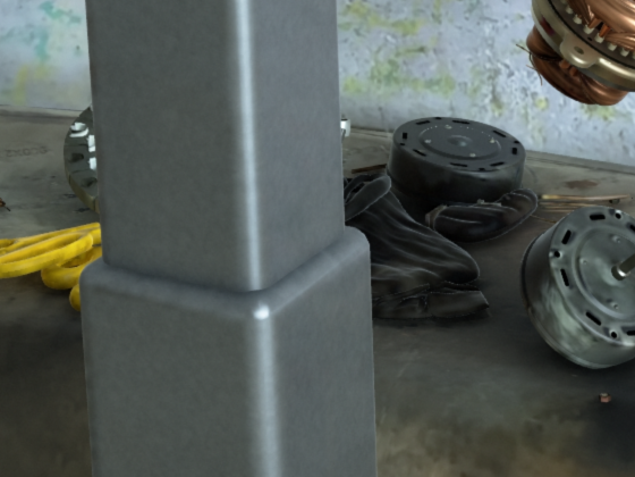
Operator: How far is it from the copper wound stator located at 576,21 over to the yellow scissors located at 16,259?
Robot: That's roughly 0.39 m.
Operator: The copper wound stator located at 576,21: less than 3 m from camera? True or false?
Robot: True
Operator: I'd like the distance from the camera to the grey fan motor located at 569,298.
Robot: 1.92 m from the camera.
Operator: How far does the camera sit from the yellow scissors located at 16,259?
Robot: Looks like 2.09 m.
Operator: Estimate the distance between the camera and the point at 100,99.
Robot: I'd say 1.68 m.
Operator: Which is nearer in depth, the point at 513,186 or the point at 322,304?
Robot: The point at 322,304 is the nearer one.
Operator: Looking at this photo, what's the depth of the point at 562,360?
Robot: Maybe 1.96 m.
